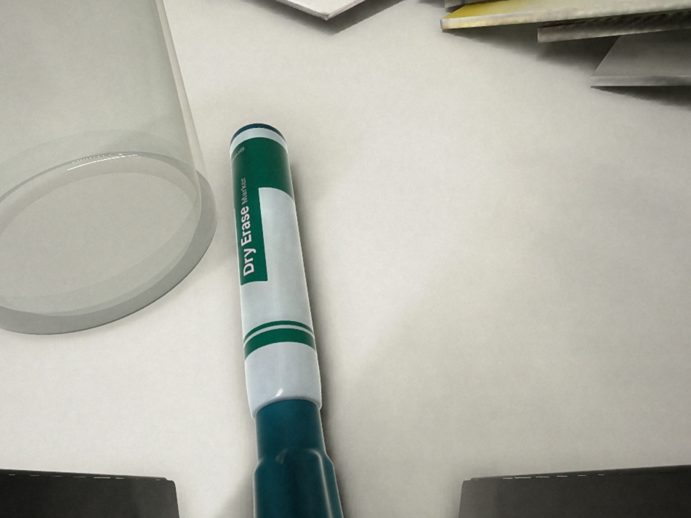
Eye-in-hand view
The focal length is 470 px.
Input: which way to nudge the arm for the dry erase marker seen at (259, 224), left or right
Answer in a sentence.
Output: To center on the dry erase marker seen at (259, 224), the arm must translate left.
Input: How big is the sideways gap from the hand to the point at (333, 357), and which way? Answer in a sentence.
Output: Lining my fingers up with the point at (333, 357) takes a sideways move of 3 mm right.
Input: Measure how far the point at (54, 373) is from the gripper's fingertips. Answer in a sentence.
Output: The separation between the fingertips and the point at (54, 373) measures 80 mm.
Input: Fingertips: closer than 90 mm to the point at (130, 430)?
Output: Yes
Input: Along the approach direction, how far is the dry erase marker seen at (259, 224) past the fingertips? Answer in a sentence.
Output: The axial distance from the jaws to the dry erase marker seen at (259, 224) is 59 mm.
